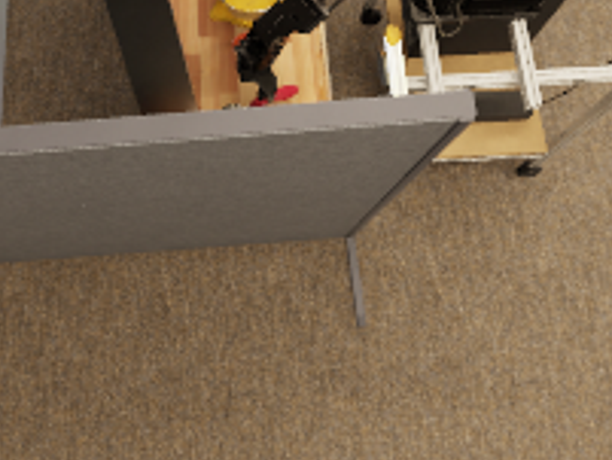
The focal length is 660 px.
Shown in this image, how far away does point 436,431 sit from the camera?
1463 mm

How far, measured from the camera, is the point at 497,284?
5.110 feet

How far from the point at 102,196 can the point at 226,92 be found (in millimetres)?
256

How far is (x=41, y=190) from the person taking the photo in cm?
88.3

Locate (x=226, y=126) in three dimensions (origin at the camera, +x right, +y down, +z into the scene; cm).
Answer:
(-9.6, -12.0, 75.4)

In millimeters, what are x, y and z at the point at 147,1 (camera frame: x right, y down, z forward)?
(-178, -252, 701)

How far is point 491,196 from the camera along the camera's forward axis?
1.609m

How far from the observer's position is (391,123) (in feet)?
2.566

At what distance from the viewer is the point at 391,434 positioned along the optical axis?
1.450m

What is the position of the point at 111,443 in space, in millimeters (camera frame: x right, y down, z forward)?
(-421, 451, 1374)

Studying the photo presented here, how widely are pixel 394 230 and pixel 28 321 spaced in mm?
852

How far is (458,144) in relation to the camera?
4.736 ft

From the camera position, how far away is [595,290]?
1579 millimetres

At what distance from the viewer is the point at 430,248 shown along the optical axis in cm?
156.1

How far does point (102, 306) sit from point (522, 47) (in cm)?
97.9
